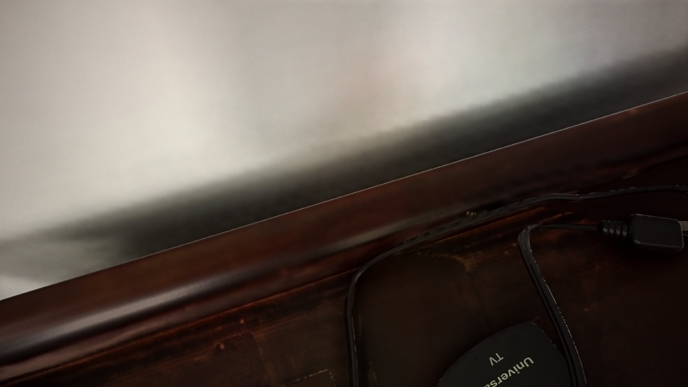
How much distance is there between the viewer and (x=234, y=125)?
0.809ft

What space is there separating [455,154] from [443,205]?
0.10m

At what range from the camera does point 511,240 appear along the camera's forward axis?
265 mm

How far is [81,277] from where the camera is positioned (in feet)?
0.74

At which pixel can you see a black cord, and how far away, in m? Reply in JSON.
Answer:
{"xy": [662, 188], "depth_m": 0.252}

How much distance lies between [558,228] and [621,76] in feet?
0.46

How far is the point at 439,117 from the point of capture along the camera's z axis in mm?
298

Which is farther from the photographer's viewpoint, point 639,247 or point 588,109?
point 588,109

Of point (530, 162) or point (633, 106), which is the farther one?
point (633, 106)

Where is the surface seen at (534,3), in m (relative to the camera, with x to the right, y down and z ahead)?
(0.087, -0.087, 0.248)

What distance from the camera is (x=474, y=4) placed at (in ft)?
0.77

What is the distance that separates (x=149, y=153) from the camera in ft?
0.79

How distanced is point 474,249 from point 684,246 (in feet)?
0.34

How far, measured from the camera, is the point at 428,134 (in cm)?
30.9

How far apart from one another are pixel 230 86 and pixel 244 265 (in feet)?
0.25

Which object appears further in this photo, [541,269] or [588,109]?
[588,109]

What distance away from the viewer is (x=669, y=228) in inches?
9.96

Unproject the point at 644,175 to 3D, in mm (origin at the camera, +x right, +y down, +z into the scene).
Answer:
(158, -10, 286)
